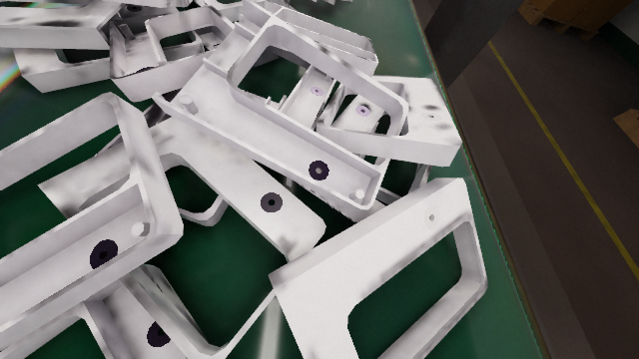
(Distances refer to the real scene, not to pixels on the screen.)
measured distance the point at (331, 219) to the point at (485, 155): 161 cm
estimated 3D distance, the point at (539, 245) to the point at (316, 149): 155 cm
the point at (234, 198)-the point at (331, 219) closer to camera: The point at (234, 198)
camera depth of the point at (198, 124): 8 cm
closer to viewer the point at (181, 84) vs the point at (539, 245): The point at (181, 84)
depth offset the point at (485, 155) relative to the point at (316, 149): 121 cm
